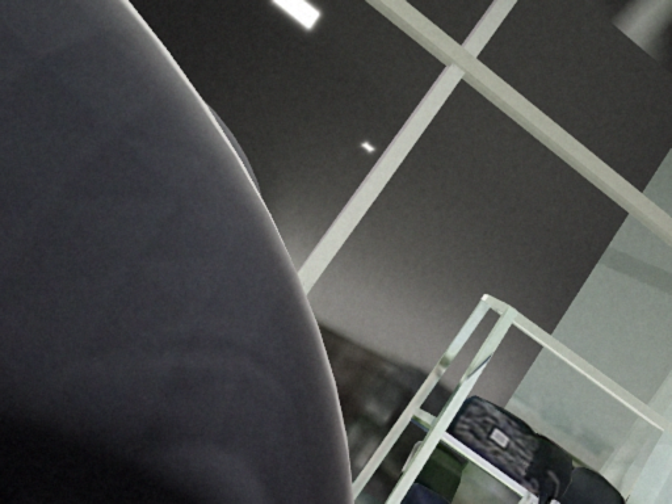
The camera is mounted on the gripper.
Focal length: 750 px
The surface at (49,100) sits 6.3 centimeters from the camera.
Seen from the camera, the surface at (51,8) lies at a depth of 7.0 centimeters.
The segment joining the surface at (141,51) and the surface at (243,230) has a length of 2.2 centimeters.
The depth of the surface at (20,222) is 5.6 centimeters.
The straight-line distance between the surface at (49,100) and the surface at (47,129) is 0.3 centimeters.
